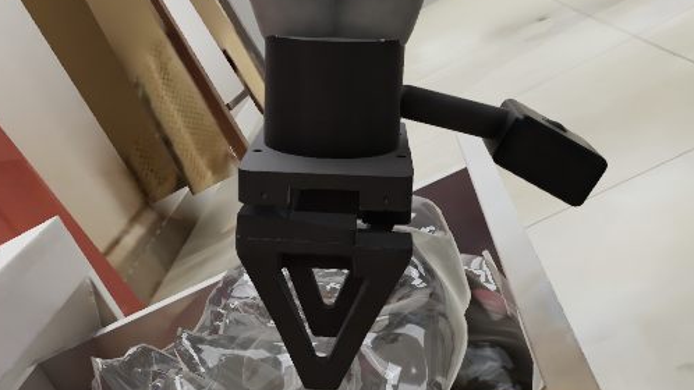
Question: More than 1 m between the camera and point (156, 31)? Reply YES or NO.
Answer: YES.

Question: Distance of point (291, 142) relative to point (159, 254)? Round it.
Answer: 1.90 m.

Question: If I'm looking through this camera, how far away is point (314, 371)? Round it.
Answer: 0.36 m.

